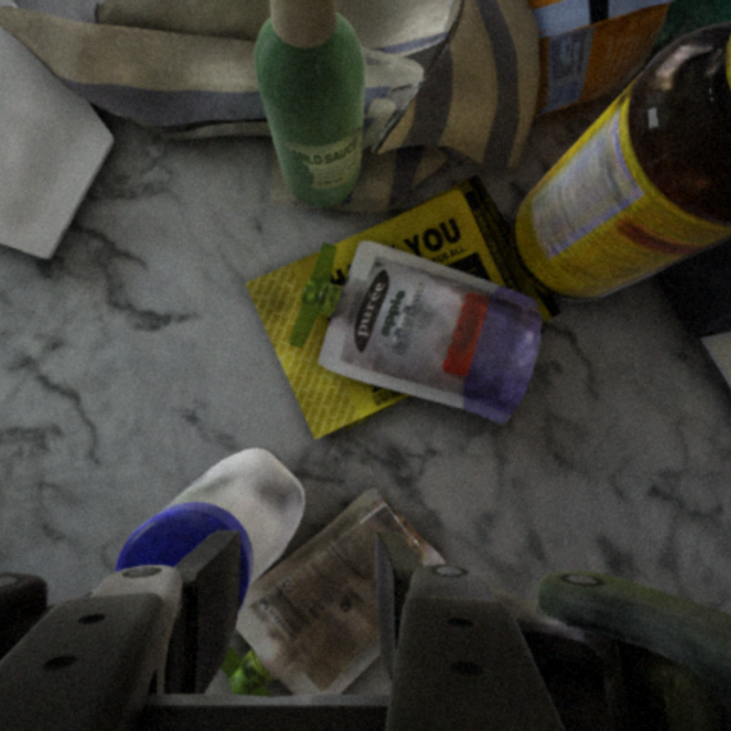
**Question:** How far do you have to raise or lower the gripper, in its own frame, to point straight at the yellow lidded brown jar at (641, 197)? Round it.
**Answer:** up 13 centimeters

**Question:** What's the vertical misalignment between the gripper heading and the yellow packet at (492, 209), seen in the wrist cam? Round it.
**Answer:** up 17 centimeters

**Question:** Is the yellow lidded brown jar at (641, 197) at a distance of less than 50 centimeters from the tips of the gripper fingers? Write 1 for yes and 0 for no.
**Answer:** 1

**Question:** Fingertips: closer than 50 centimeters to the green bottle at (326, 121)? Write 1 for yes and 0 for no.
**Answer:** 1

